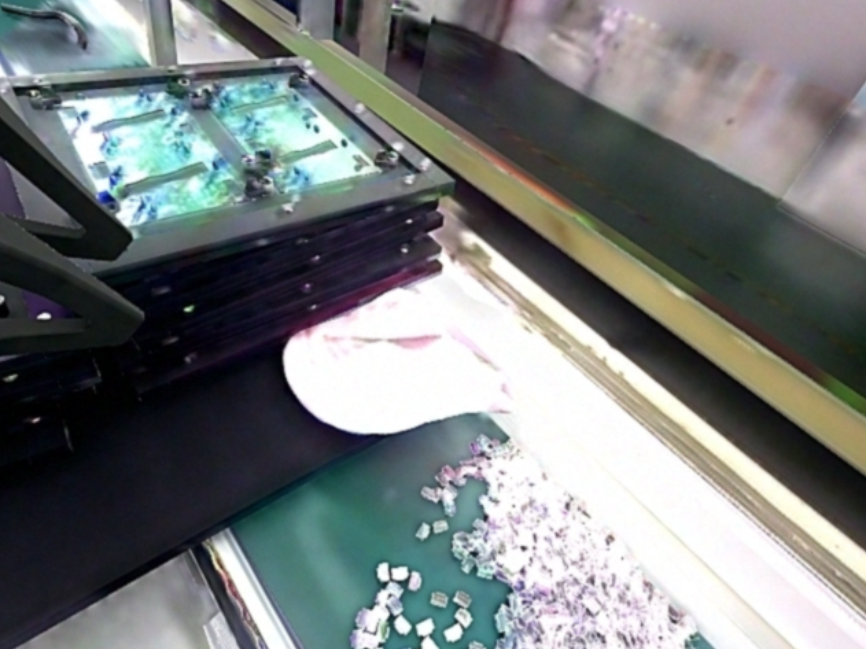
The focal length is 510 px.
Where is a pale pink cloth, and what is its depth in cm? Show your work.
Pixel: (397, 371)
Edge pixels: (287, 377), (470, 348)
Size in the image = sqrt((470 - 287)^2 + (377 - 348)^2) = 185 px
Physical size: about 13.7 cm
Distance from the camera = focal length * physical size / size in the image = 510 * 13.7 / 185 = 37.8 cm
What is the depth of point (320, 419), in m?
0.353
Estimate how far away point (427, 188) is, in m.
0.393
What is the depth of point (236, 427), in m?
0.350
